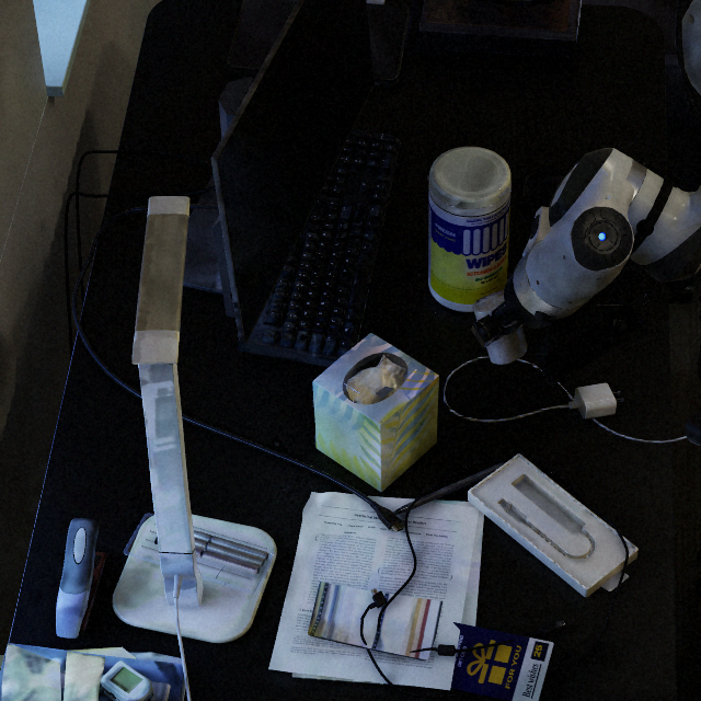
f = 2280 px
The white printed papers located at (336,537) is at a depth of 2.8 m.
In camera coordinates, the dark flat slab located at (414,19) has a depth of 3.5 m.
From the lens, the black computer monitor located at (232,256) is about 2.8 m away.
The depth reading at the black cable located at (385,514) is 2.8 m.
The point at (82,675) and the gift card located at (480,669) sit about 0.5 m from each other.
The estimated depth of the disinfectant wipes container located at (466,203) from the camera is 2.9 m.
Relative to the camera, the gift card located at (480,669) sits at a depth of 2.7 m.
